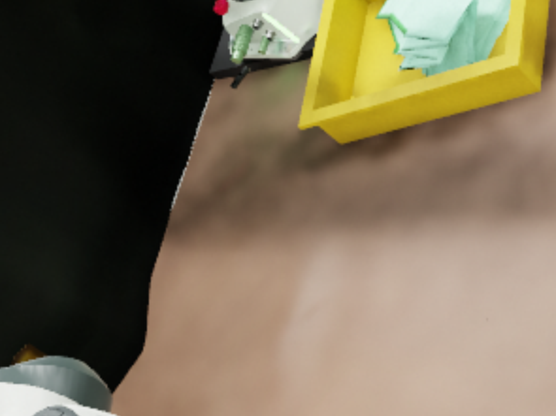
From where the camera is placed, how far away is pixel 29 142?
1715mm

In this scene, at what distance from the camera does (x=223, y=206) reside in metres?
1.825

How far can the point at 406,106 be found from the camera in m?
1.594

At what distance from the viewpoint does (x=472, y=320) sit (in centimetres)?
140.2

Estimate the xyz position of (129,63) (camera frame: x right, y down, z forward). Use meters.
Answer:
(-0.234, -0.228, 1.870)

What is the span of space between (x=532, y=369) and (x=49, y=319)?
2.360 feet

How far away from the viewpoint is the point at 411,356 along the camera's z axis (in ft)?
4.714

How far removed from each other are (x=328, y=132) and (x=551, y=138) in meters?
0.355

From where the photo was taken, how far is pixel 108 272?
5.869 ft

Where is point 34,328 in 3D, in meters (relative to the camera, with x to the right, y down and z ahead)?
(-0.345, 0.172, 1.679)

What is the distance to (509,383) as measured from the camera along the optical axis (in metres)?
1.324

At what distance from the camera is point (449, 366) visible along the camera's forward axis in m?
1.392

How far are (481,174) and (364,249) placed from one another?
0.625 feet

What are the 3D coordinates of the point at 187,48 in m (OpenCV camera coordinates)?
(-0.149, -0.264, 1.964)

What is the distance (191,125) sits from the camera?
77.12 inches
